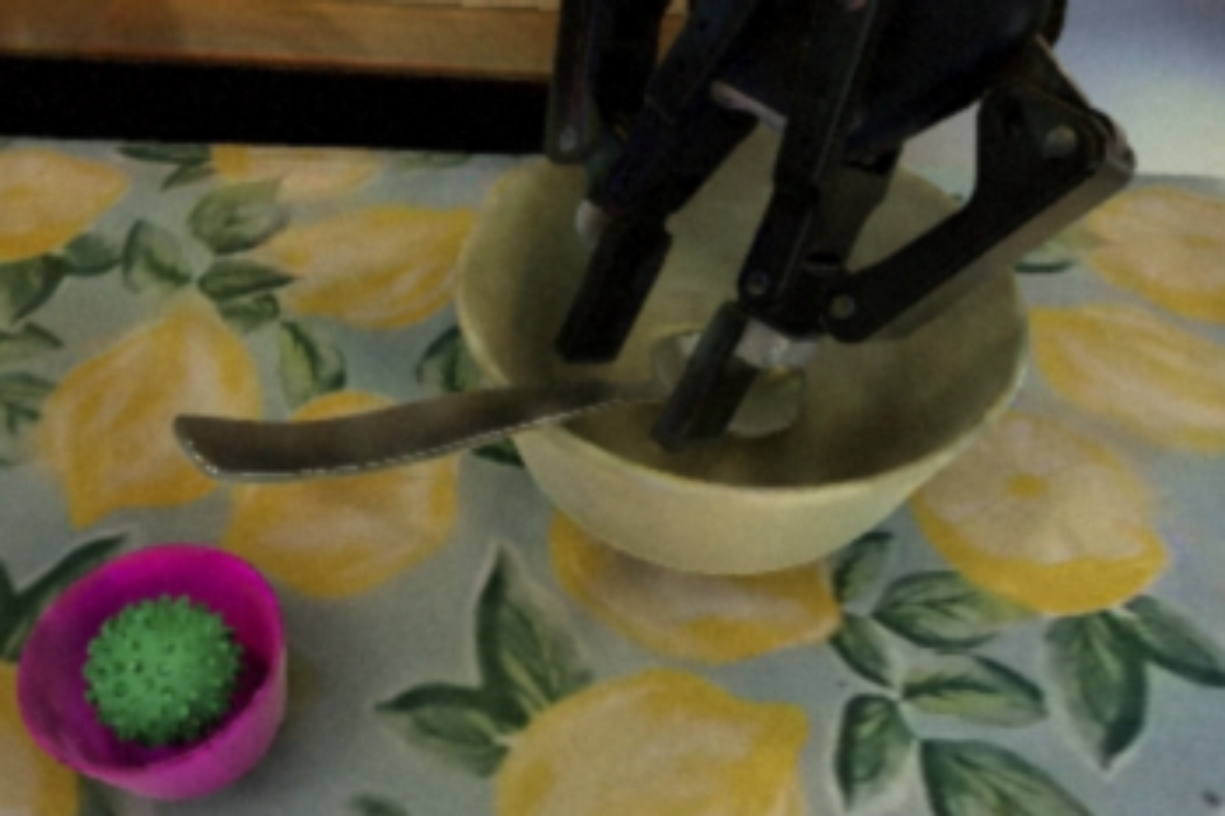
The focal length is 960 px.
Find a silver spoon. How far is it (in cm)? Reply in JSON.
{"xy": [271, 443], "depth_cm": 16.4}
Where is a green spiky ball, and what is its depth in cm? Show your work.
Pixel: (134, 684)
Edges: (164, 595), (164, 748)
Apparent size = 748 - 595 = 153 px
True size ≈ 3.6 cm
Distance from the camera = focal length * true size / apparent size = 960 * 3.6 / 153 = 22.6 cm
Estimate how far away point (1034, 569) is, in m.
0.274
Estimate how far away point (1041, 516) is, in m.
0.281
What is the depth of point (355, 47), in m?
0.367
